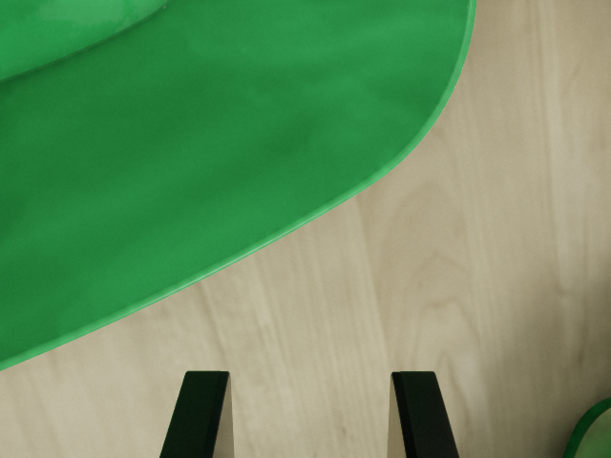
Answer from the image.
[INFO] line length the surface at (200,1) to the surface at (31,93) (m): 0.056
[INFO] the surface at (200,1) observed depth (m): 0.219
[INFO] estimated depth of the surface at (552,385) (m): 0.339
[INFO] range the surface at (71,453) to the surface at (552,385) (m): 0.212
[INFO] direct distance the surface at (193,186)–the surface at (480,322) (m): 0.167
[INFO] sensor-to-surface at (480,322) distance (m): 0.311
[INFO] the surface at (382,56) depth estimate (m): 0.190
